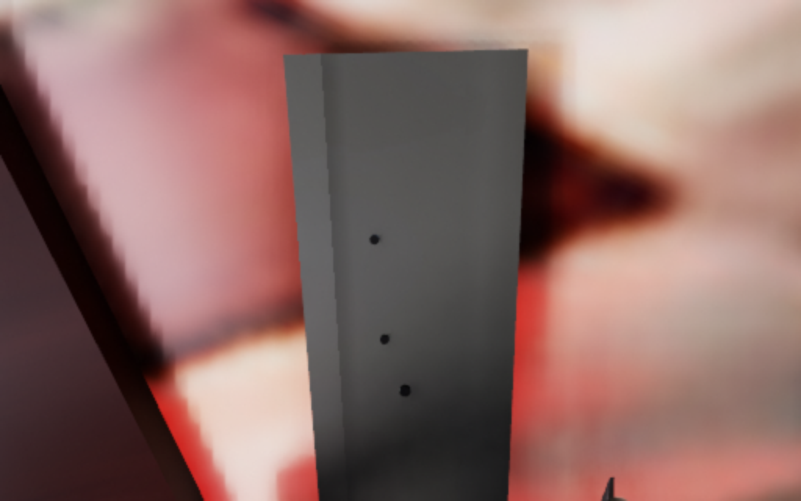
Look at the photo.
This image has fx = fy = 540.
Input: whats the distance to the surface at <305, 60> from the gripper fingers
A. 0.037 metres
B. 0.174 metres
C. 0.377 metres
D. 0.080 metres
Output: D
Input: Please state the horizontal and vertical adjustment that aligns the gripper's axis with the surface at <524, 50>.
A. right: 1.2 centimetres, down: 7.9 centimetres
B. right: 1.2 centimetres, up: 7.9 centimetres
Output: B
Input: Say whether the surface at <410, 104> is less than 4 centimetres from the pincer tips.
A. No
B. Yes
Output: A
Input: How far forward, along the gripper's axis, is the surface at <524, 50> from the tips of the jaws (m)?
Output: 0.009 metres
